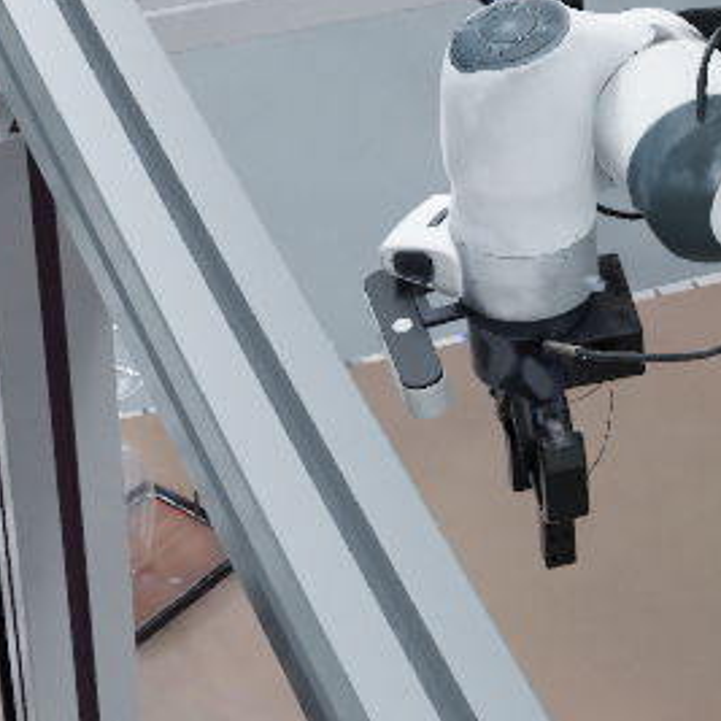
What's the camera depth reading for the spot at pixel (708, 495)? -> 2.45 m
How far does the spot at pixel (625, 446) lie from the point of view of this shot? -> 2.51 m
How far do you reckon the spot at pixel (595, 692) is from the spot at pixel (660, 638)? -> 0.09 m
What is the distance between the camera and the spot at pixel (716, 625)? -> 2.32 m
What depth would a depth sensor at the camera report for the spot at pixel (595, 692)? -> 2.26 m
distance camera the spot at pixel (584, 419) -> 2.54 m
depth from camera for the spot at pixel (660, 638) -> 2.31 m
